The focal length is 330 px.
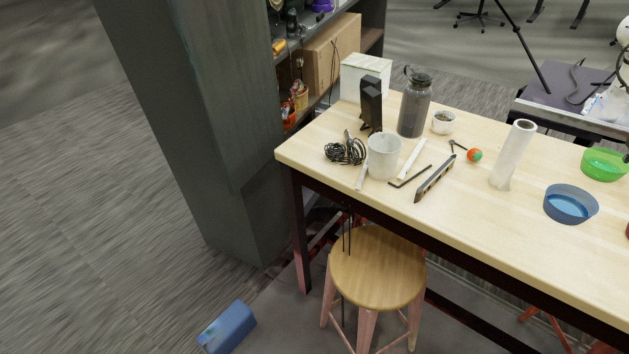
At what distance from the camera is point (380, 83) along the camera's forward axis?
1.134 meters

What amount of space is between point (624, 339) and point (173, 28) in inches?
55.57

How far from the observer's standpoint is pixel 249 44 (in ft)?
3.893

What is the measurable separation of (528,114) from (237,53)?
3.896 feet

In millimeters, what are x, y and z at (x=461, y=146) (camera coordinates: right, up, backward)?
(490, 102, -1100)

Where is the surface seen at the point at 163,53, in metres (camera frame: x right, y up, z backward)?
(-0.511, 0.419, -1.121)

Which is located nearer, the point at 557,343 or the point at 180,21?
the point at 180,21

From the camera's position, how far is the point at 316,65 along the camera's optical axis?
1.753 m

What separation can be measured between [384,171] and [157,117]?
39.25 inches

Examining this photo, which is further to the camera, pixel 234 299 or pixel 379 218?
pixel 234 299

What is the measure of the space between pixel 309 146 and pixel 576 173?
82.1 cm

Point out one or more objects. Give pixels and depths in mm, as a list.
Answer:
- white hollow cylinder (527, 132): 825 mm
- dark water bottle (415, 109): 1069 mm
- white tub (388, 149): 1020 mm
- green bowl (599, 163): 1015 mm
- blue bowl (577, 199): 894 mm
- stool (399, 279): 1109 mm

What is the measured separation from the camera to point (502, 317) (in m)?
1.637

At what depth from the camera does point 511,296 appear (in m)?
1.712

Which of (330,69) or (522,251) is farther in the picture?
(330,69)

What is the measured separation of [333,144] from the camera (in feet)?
3.546

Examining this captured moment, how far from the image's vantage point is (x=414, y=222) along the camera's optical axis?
35.62 inches

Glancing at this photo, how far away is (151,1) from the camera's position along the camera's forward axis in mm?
997
